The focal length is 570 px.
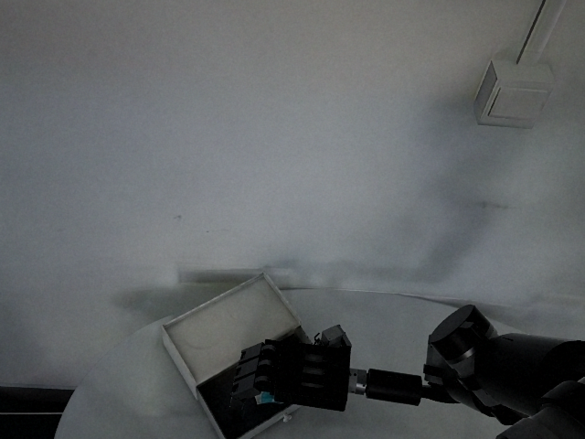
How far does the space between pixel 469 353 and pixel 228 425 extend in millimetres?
559

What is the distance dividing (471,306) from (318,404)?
1.175 feet

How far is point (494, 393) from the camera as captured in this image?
0.601m

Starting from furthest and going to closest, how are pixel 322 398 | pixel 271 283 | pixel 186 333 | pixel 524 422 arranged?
pixel 271 283, pixel 186 333, pixel 322 398, pixel 524 422

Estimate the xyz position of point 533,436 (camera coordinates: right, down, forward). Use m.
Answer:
(0.158, 0.142, 0.370)

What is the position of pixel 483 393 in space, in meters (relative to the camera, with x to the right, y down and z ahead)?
(0.232, 0.211, 0.684)

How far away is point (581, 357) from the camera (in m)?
0.493

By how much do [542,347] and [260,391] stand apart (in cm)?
54.4

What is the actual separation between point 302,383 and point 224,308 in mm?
266

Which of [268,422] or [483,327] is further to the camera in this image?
[268,422]

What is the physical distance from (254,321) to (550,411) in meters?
0.789

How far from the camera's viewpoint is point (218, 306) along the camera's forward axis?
114.7 cm

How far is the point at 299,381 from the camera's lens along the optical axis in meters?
0.946

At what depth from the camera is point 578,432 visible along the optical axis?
14.22 inches

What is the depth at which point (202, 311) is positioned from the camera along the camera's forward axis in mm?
1138

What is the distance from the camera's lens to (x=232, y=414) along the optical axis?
3.349ft

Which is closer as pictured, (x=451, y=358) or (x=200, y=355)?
(x=451, y=358)

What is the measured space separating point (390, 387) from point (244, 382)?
247mm

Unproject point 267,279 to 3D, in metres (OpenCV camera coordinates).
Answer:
(-0.053, 0.126, 1.190)

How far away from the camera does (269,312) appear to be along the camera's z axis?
45.20 inches

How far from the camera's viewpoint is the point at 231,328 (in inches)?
44.03

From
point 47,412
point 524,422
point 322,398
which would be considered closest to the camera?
point 524,422

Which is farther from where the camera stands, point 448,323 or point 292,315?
point 292,315
